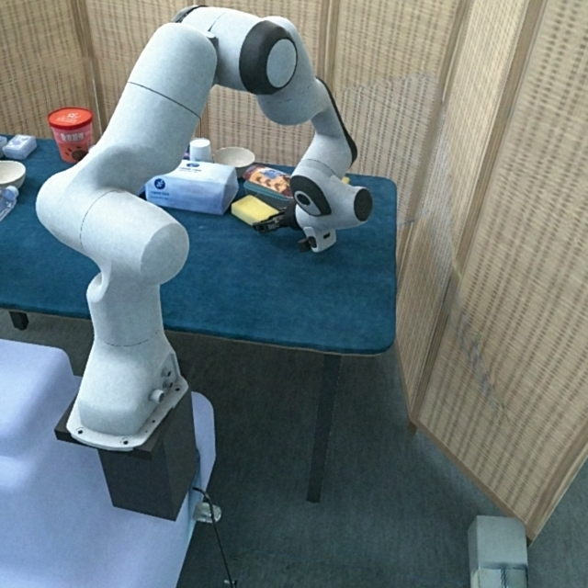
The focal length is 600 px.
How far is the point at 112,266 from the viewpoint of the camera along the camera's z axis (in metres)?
0.820

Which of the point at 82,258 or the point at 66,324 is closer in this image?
the point at 82,258

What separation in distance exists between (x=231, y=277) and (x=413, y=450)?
3.107ft

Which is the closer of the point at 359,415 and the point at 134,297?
the point at 134,297

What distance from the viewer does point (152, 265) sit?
31.38 inches

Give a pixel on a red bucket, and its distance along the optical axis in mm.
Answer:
[81,137], 1659 mm

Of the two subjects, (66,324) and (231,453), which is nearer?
(231,453)

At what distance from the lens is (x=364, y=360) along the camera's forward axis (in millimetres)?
2215

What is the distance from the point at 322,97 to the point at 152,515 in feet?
2.998

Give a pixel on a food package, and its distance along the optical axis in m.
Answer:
(258,176), 1.536 m

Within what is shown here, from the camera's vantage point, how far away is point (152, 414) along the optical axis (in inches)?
40.07

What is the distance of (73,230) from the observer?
833 mm

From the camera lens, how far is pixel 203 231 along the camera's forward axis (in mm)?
1484

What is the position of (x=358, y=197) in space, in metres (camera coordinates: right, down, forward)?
(0.133, -0.198, 1.226)

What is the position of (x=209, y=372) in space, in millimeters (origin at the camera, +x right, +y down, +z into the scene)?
(-302, 280, 2131)

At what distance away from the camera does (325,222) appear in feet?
4.244

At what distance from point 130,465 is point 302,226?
0.620 m

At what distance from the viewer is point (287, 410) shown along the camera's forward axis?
2.022 m

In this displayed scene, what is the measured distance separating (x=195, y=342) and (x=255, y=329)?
1.058 metres
